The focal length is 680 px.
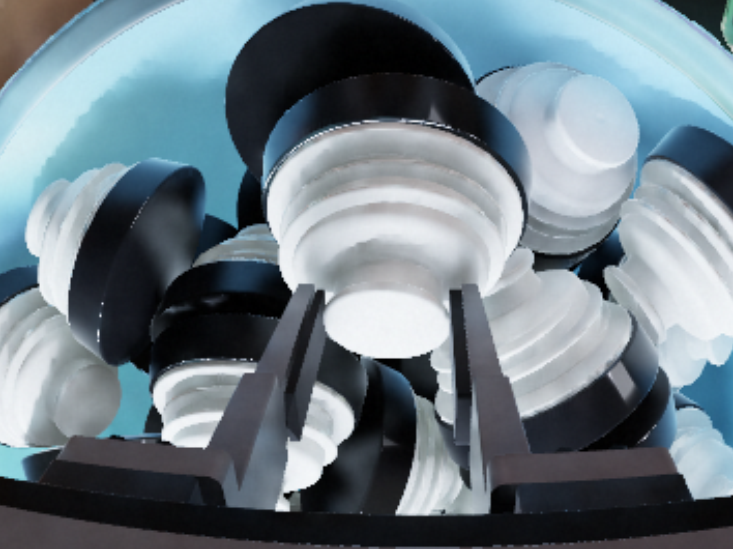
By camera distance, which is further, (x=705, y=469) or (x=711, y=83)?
(x=705, y=469)

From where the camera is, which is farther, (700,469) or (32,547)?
(700,469)

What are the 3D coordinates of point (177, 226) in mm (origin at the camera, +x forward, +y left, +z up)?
(234, 67, 16)

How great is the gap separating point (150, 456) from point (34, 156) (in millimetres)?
176

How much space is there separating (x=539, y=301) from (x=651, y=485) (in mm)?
119

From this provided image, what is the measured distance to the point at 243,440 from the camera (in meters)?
0.109

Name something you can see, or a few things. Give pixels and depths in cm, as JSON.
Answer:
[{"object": "lid", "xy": [723, 251], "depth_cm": 18.0}]

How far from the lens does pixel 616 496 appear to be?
82mm

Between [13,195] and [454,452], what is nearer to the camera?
[454,452]

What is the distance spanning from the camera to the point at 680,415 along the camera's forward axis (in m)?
0.252

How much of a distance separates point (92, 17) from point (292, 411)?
146mm

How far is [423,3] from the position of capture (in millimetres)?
217

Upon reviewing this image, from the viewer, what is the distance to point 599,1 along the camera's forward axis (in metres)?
0.174

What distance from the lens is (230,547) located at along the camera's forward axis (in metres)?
0.074

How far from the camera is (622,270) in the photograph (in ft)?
0.687

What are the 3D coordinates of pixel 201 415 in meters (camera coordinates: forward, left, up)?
(0.203, 0.051, -0.043)

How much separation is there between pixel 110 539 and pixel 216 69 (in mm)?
210

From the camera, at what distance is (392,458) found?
9.13 inches
